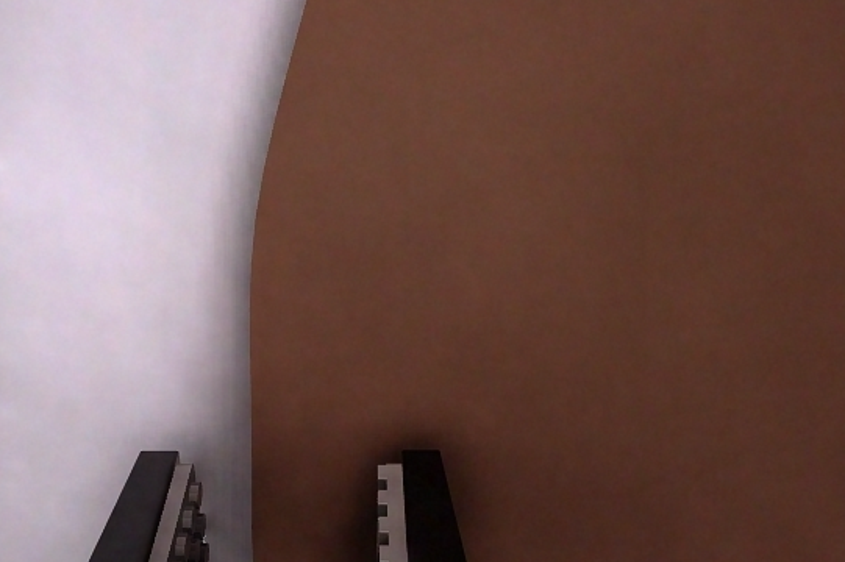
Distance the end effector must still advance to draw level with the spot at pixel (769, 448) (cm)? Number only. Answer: 0.6
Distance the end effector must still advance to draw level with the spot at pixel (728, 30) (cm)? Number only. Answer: 0.7
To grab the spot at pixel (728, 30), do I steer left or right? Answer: right
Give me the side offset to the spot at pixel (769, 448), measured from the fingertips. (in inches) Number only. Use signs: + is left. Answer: -2.4
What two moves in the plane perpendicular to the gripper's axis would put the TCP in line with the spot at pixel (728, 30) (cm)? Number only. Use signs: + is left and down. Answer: (-4.6, -6.3)
